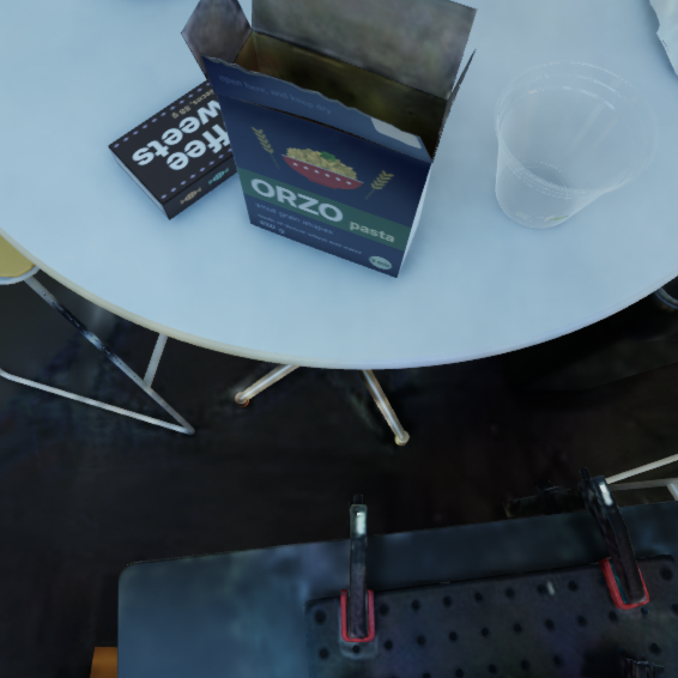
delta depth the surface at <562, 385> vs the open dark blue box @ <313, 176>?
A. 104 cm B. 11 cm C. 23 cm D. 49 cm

A

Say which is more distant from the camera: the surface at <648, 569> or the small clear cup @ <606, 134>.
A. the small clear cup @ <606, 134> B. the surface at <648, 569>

B

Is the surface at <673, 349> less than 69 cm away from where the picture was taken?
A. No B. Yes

A

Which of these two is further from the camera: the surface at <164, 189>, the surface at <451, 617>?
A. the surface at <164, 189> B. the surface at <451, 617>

B

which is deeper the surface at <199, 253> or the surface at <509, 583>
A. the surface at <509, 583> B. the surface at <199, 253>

A

